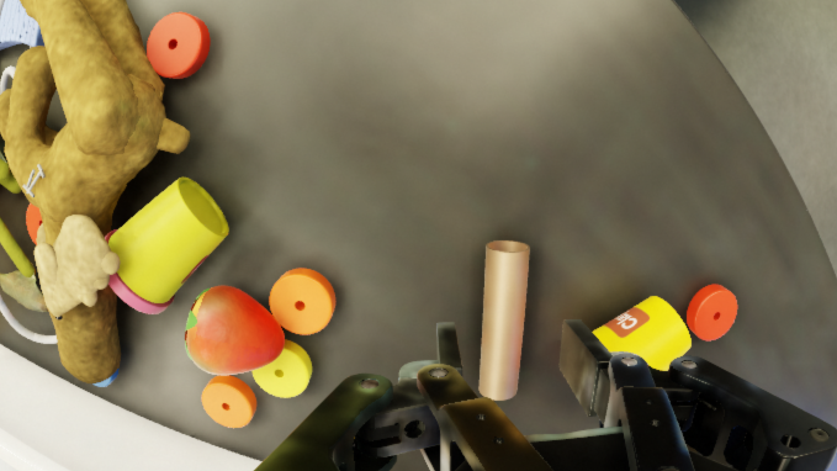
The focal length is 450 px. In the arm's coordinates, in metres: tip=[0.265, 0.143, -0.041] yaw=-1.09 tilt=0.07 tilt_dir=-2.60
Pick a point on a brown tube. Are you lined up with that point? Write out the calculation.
Brown tube: pixel (501, 365)
Spot straight below the gripper: (490, 297)
Error right in the picture ≈ 0.006 m
Error up in the picture ≈ -0.036 m
Picture right, in the arm's axes = (cos(yaw), sin(yaw)) = (cos(-1.09), sin(-1.09)) = (0.462, -0.887)
Picture up, in the arm's axes = (-sin(yaw), cos(yaw)) = (0.887, 0.462)
Move = error right * picture right + error up * picture up = 0.006 * (0.462, -0.887) + (-0.036) * (0.887, 0.462) = (-0.029, -0.022) m
Target = tip + move = (0.265, 0.143) + (-0.029, -0.022) = (0.236, 0.121) m
Length of the move = sqrt((-0.029)^2 + (-0.022)^2) = 0.036 m
Lined up (within 0.02 m)? 0.036 >= 0.02, so no
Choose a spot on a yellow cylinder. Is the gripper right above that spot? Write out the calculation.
Yellow cylinder: pixel (176, 237)
Spot straight below the gripper: (490, 297)
Error right in the picture ≈ -0.143 m
Error up in the picture ≈ 0.039 m
Picture right, in the arm's axes = (cos(yaw), sin(yaw)) = (cos(-1.09), sin(-1.09)) = (0.462, -0.887)
Picture up, in the arm's axes = (-sin(yaw), cos(yaw)) = (0.887, 0.462)
Move = error right * picture right + error up * picture up = -0.143 * (0.462, -0.887) + 0.039 * (0.887, 0.462) = (-0.031, 0.145) m
Target = tip + move = (0.265, 0.143) + (-0.031, 0.145) = (0.234, 0.288) m
Length of the move = sqrt((-0.031)^2 + 0.145^2) = 0.148 m
Lined up (within 0.02 m)? 0.148 >= 0.02, so no
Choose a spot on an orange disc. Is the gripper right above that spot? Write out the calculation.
Orange disc: pixel (297, 296)
Spot straight below the gripper: (490, 297)
Error right in the picture ≈ -0.096 m
Error up in the picture ≈ -0.001 m
Picture right, in the arm's axes = (cos(yaw), sin(yaw)) = (cos(-1.09), sin(-1.09)) = (0.462, -0.887)
Picture up, in the arm's axes = (-sin(yaw), cos(yaw)) = (0.887, 0.462)
Move = error right * picture right + error up * picture up = -0.096 * (0.462, -0.887) + (-0.001) * (0.887, 0.462) = (-0.045, 0.085) m
Target = tip + move = (0.265, 0.143) + (-0.045, 0.085) = (0.220, 0.228) m
Length of the move = sqrt((-0.045)^2 + 0.085^2) = 0.096 m
Lined up (within 0.02 m)? 0.096 >= 0.02, so no
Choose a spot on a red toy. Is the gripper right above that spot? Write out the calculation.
Red toy: pixel (221, 322)
Spot straight below the gripper: (490, 297)
Error right in the picture ≈ -0.127 m
Error up in the picture ≈ -0.001 m
Picture right, in the arm's axes = (cos(yaw), sin(yaw)) = (cos(-1.09), sin(-1.09)) = (0.462, -0.887)
Picture up, in the arm's axes = (-sin(yaw), cos(yaw)) = (0.887, 0.462)
Move = error right * picture right + error up * picture up = -0.127 * (0.462, -0.887) + (-0.001) * (0.887, 0.462) = (-0.060, 0.112) m
Target = tip + move = (0.265, 0.143) + (-0.060, 0.112) = (0.205, 0.255) m
Length of the move = sqrt((-0.060)^2 + 0.112^2) = 0.127 m
Lined up (within 0.02 m)? 0.127 >= 0.02, so no
